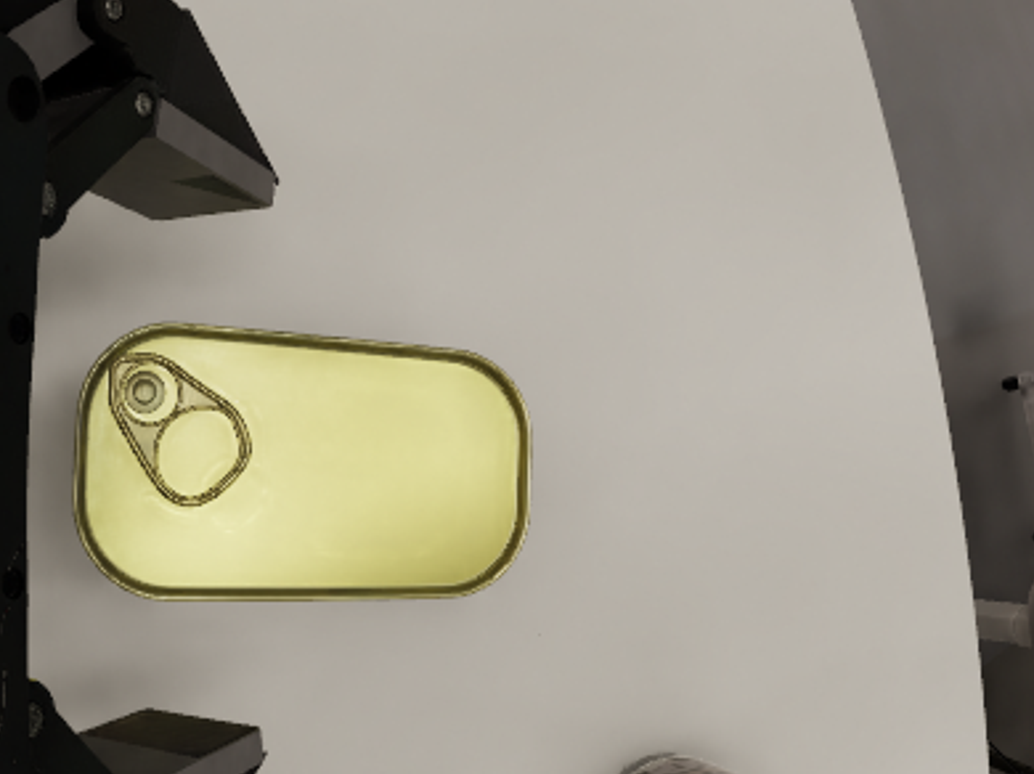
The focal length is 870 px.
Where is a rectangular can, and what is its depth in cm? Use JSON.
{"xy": [266, 457], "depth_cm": 17.3}
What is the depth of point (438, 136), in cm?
24.9
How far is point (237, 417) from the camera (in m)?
0.168
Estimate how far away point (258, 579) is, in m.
0.172
